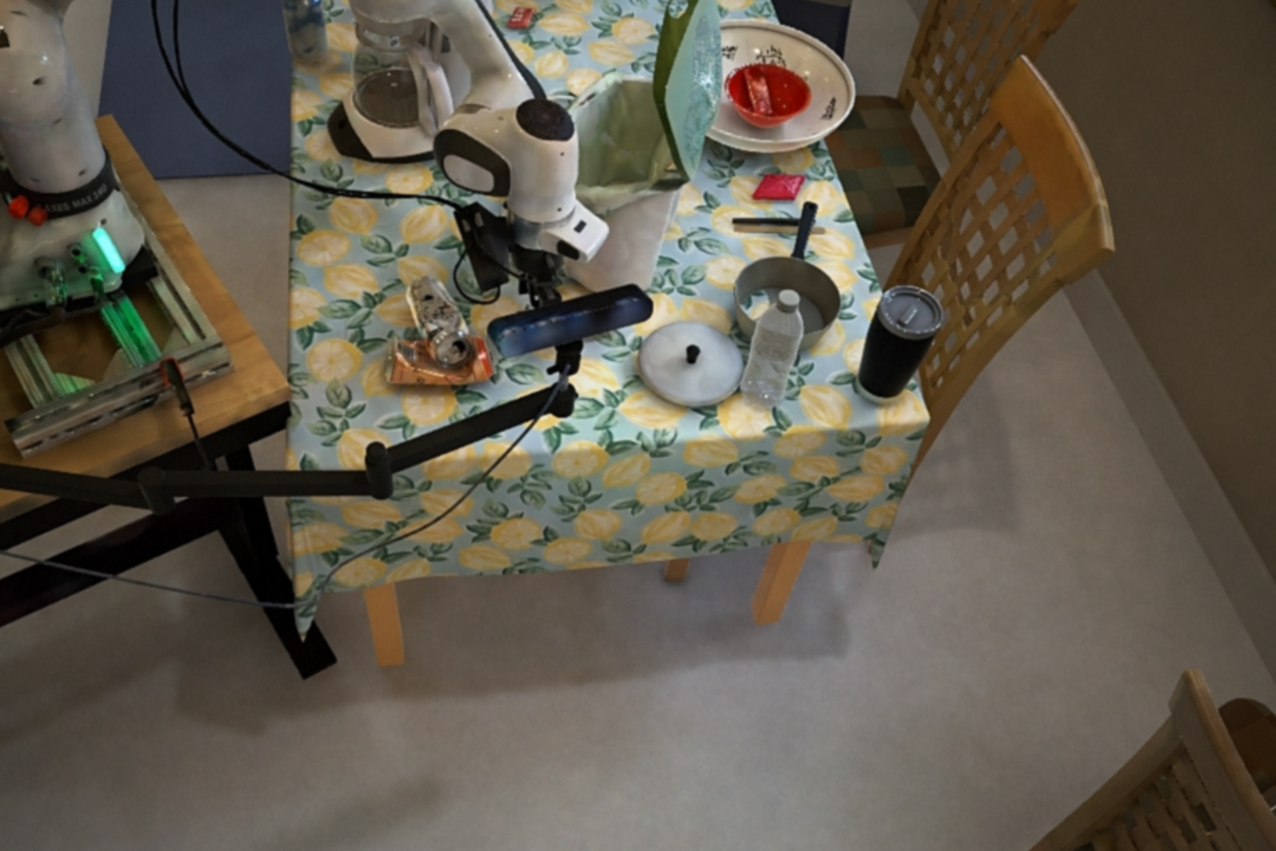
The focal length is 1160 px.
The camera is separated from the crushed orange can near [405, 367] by one hundred fifty-seven centimetres.
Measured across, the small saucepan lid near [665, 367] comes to fifteen centimetres.
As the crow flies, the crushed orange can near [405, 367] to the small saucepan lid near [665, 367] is thirty-six centimetres.
